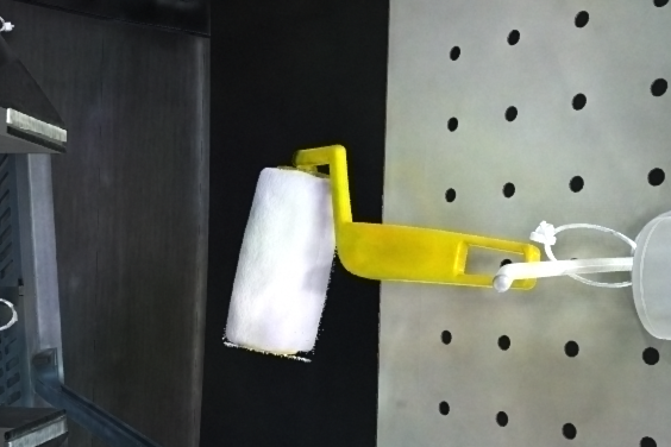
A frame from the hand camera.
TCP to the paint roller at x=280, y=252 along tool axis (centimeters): 16.3
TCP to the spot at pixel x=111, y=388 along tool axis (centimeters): 34.7
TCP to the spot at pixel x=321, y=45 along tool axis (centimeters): 31.3
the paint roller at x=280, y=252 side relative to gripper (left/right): right
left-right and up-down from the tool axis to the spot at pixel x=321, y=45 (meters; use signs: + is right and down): 0.012, -0.144
